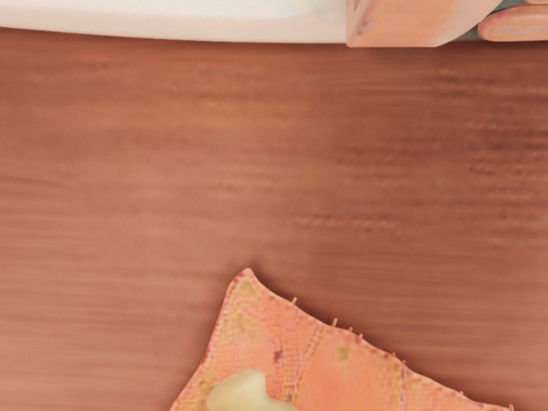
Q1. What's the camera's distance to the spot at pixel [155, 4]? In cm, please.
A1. 15.9 cm

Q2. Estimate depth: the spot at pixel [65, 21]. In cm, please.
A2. 17.1 cm

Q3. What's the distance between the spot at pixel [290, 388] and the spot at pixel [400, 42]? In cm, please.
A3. 10.2 cm

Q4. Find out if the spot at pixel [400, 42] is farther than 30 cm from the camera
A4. no

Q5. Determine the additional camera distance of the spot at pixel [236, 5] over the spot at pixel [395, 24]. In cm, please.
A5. 3.5 cm

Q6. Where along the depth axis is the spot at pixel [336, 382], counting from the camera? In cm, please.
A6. 17.1 cm

